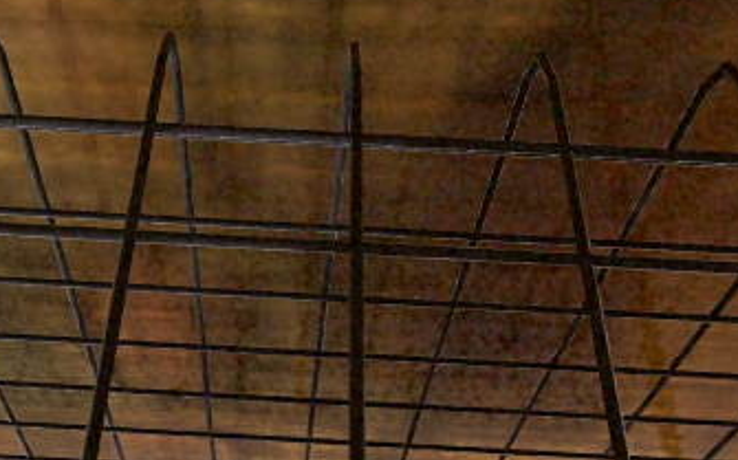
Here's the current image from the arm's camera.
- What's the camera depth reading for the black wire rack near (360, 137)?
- around 2.4 inches
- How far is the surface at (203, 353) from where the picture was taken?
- around 4.3 inches
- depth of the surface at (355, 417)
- around 1.9 inches
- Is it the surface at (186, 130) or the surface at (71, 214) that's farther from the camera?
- the surface at (71, 214)
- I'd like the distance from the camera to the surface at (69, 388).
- around 4.6 inches
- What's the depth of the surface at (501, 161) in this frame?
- around 3.2 inches
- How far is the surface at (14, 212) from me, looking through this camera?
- around 3.4 inches
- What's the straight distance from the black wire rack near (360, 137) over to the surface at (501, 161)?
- around 0.9 inches
